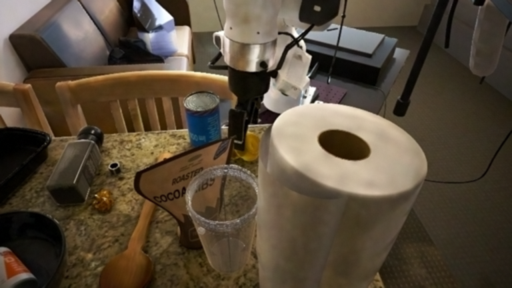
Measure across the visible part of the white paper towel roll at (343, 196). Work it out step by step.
Physical size: about 14.0 cm
Endpoints: (257, 194), (415, 198)
Size in pixels = sqrt((415 - 257)^2 + (198 - 194)^2) = 158 px
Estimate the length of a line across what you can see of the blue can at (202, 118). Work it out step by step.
Physical size: about 7.1 cm
Endpoints: (186, 121), (220, 115)
Size in pixels = sqrt((220 - 186)^2 + (121 - 115)^2) = 35 px
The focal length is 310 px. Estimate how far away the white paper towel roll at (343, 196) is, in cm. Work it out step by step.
Distance = focal length * physical size / size in pixels = 310 * 14.0 / 158 = 27.5 cm
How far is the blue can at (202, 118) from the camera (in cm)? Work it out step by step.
Distance = focal length * physical size / size in pixels = 310 * 7.1 / 35 = 62.9 cm
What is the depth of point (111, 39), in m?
2.12
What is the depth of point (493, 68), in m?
0.99
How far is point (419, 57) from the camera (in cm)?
110.8
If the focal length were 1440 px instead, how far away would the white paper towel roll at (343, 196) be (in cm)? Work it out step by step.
Distance = focal length * physical size / size in pixels = 1440 * 14.0 / 158 = 127.6 cm
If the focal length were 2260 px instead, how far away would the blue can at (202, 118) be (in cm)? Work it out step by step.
Distance = focal length * physical size / size in pixels = 2260 * 7.1 / 35 = 458.5 cm
